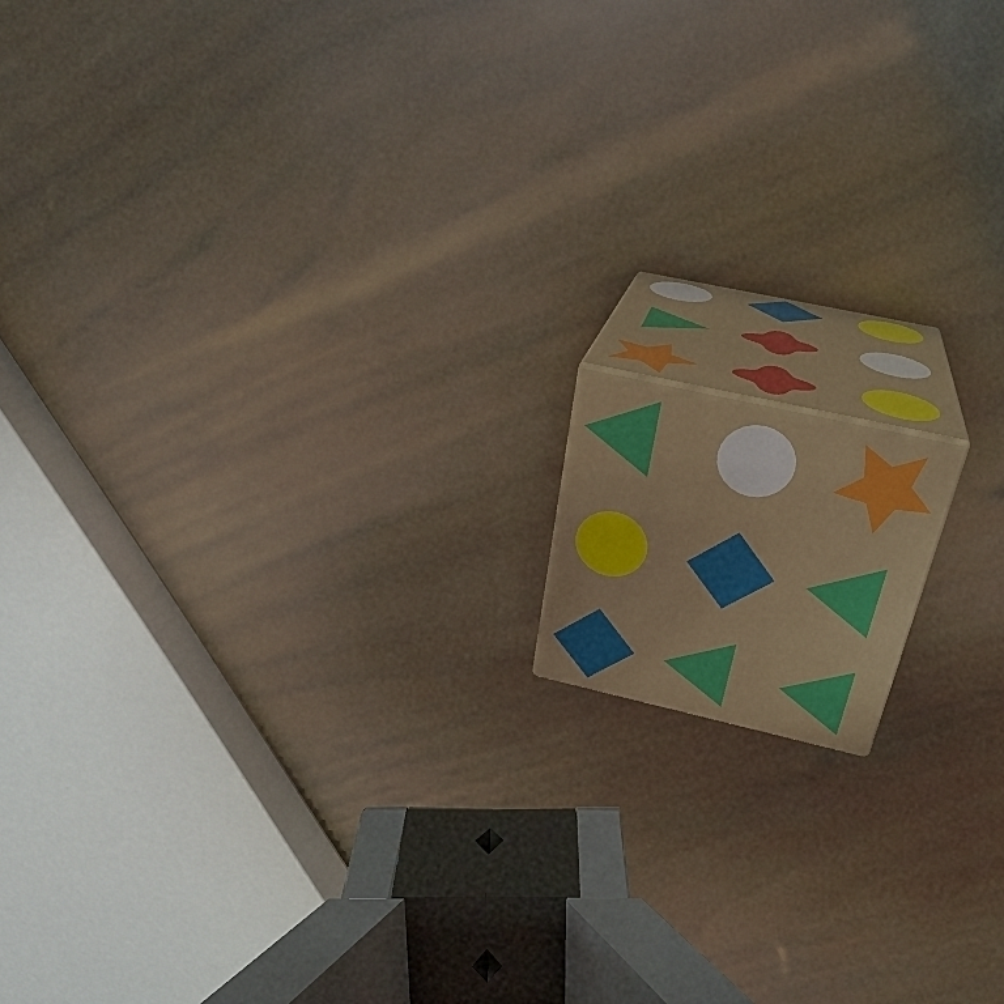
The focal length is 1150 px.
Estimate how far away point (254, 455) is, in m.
0.244
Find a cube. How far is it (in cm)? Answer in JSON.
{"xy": [825, 464], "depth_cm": 15.8}
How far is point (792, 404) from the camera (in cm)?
15.7
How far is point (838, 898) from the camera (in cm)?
25.8
